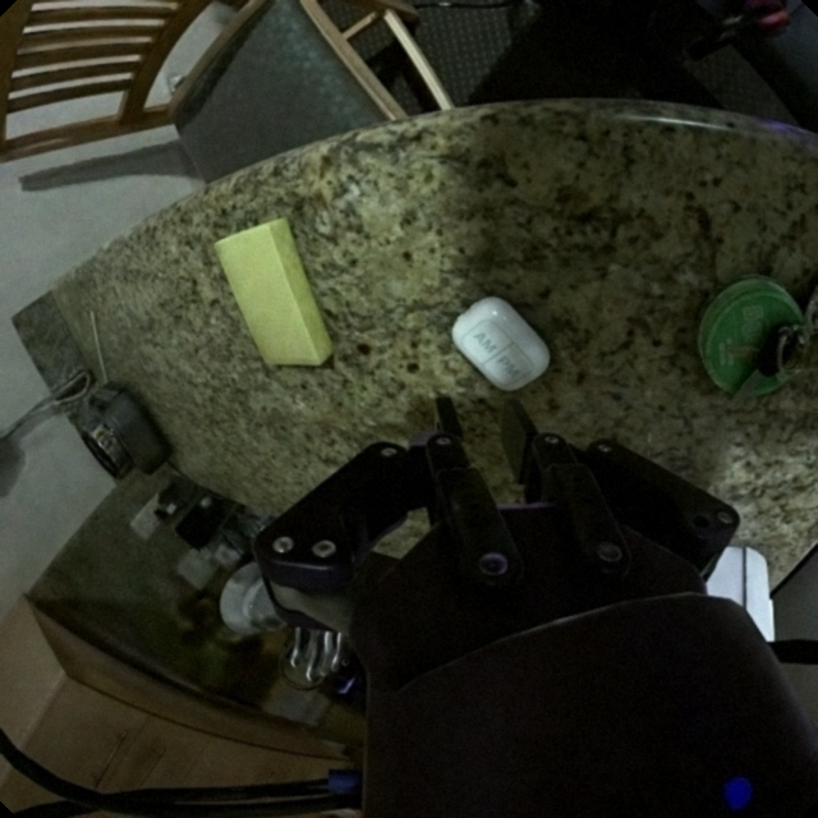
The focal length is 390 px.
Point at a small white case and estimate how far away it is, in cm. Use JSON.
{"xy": [524, 359], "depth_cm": 22.2}
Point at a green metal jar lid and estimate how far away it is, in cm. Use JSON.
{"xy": [747, 312], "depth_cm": 14.6}
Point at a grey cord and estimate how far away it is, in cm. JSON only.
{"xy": [8, 432], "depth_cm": 46.4}
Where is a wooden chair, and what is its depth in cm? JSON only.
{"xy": [309, 67], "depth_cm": 42.6}
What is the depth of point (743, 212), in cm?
12.9
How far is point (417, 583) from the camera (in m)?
0.075
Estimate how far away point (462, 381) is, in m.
0.280
